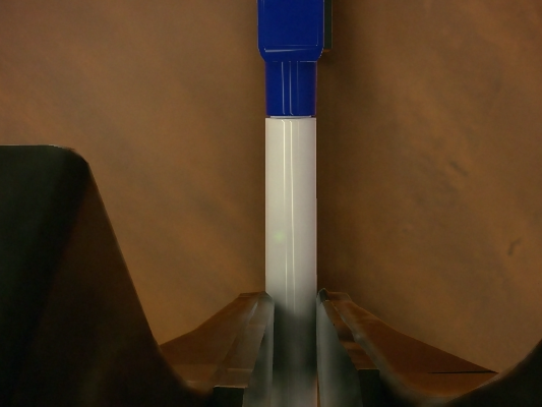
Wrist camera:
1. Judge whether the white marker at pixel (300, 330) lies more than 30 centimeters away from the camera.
no
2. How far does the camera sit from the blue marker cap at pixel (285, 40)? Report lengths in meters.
0.117 meters
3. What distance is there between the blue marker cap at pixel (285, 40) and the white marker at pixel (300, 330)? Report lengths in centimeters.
5.1 centimeters
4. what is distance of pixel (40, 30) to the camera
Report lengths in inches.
5.8 inches
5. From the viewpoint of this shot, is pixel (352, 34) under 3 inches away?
no
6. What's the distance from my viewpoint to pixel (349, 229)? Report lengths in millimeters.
152 millimeters
